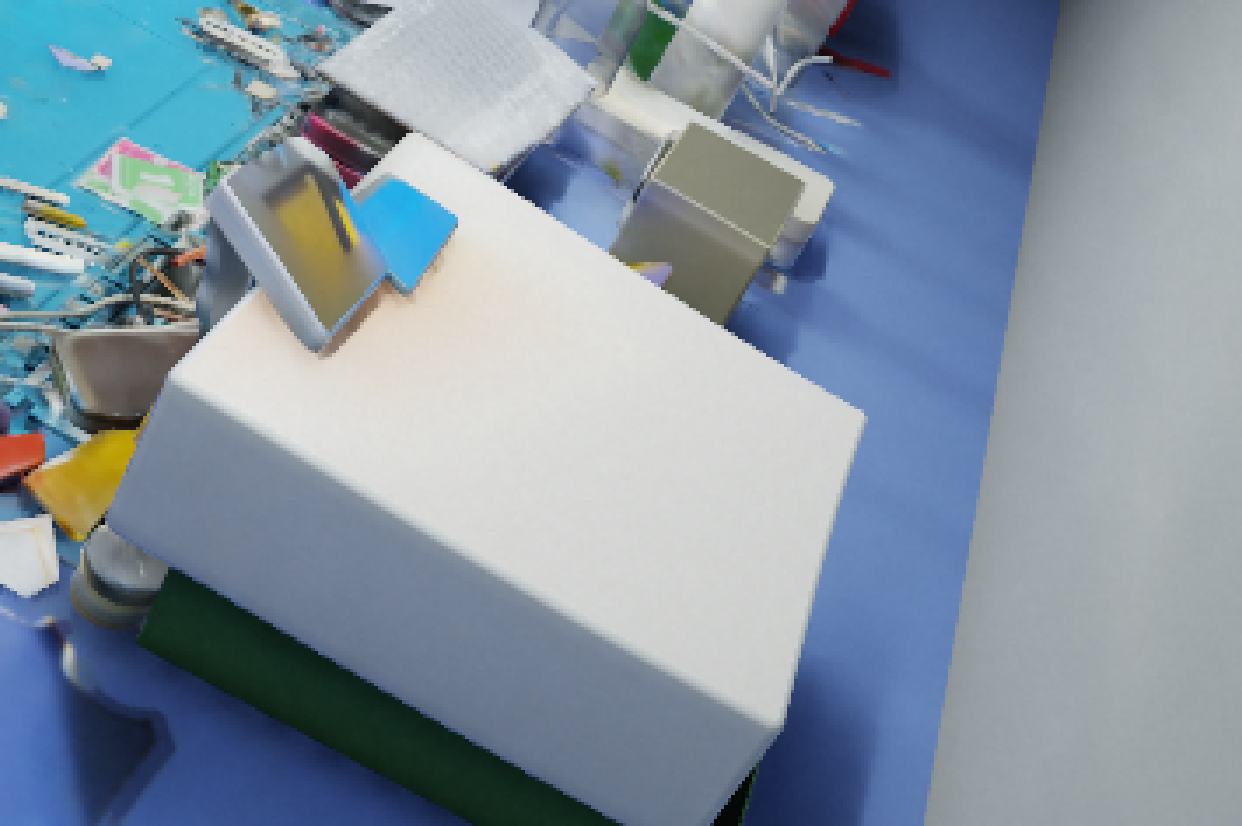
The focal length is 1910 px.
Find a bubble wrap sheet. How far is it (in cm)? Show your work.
Location: (446, 57)
Opposite edges: (380, 21), (549, 136)
Span in pixels = sqrt((549 - 380)^2 + (136 - 21)^2) = 204 px
Real span ≈ 9.8 cm
Depth = focal length * real span / span in pixels = 1910 * 9.8 / 204 = 91.8 cm
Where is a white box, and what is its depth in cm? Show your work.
Location: (446, 519)
Opposite edges: (229, 311), (801, 644)
Span in pixels = sqrt((801 - 229)^2 + (644 - 311)^2) = 662 px
Real span ≈ 22.0 cm
Depth = focal length * real span / span in pixels = 1910 * 22.0 / 662 = 63.5 cm
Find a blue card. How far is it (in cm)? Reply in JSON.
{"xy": [400, 229], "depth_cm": 70.1}
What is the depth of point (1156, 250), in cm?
95.5
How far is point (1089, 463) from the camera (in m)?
0.860
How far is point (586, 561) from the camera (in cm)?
62.9
